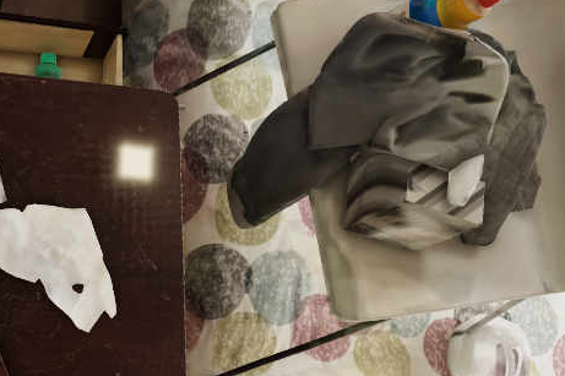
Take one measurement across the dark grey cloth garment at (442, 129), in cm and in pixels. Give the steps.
Actual span ≈ 34.3 cm
Edges: (267, 117), (543, 137)
Span in the image = √((543 - 267)² + (137 - 117)²) = 277 px
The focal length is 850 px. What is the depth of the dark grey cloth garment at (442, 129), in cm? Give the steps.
Depth = focal length × actual span / span in the image = 850 × 34.3 / 277 = 105.3 cm
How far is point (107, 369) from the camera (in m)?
1.040
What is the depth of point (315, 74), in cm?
113.8
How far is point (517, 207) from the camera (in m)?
1.214
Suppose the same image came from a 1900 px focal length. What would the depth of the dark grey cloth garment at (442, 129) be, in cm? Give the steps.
Depth = focal length × actual span / span in the image = 1900 × 34.3 / 277 = 235.3 cm
